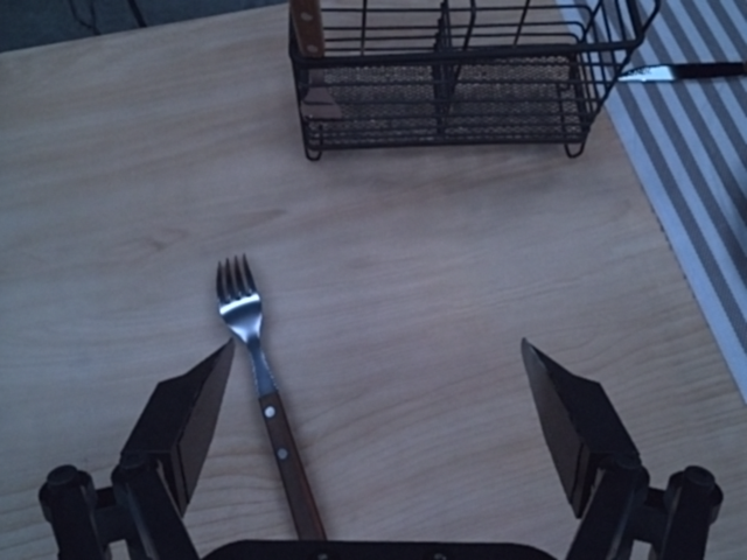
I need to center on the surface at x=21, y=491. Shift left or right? left
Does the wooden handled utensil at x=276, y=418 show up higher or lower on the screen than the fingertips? lower
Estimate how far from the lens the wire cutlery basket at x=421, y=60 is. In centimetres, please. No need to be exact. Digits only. 35
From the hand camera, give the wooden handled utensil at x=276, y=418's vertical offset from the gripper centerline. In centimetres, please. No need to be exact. down: 14
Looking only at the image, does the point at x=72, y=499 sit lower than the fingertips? yes
